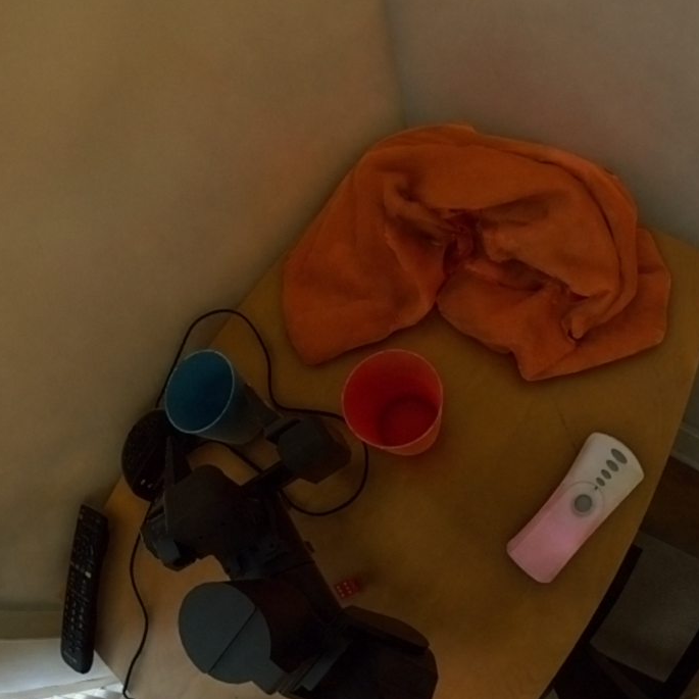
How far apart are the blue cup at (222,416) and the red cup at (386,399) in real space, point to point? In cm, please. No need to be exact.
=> 15 cm.
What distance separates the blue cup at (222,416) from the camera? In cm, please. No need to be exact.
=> 34 cm.
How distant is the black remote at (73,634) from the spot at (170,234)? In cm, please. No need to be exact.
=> 47 cm.
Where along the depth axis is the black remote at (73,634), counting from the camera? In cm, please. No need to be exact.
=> 35 cm.
